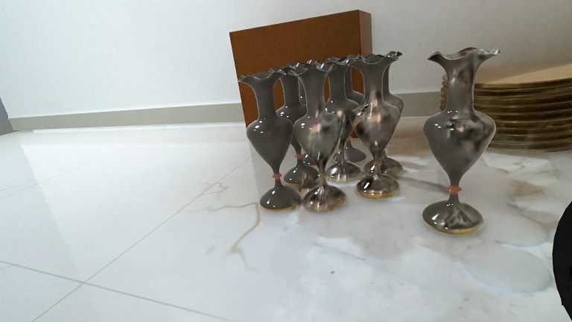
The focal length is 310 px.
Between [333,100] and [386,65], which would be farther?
[333,100]

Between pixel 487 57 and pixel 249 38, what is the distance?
0.715 m

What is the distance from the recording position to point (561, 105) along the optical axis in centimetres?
62.5

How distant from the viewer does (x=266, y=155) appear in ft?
1.807

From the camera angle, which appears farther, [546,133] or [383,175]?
[546,133]

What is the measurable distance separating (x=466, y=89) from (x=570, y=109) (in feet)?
1.328

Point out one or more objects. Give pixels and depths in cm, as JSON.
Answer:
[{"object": "standing vase", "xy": [462, 125], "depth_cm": 39.3}]

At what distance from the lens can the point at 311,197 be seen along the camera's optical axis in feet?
1.865

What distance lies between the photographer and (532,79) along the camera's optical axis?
0.633 m

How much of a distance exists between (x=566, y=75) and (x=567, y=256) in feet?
2.362

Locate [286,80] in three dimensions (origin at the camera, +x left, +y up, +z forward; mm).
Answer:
(-1, 161, 614)

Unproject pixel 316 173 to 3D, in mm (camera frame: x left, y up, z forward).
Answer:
(-67, -27, 685)

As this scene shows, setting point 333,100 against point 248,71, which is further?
point 248,71

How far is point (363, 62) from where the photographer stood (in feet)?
1.647

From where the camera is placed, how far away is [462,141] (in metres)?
0.395

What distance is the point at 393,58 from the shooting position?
49.3cm

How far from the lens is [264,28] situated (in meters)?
0.911

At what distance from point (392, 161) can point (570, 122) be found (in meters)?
0.372
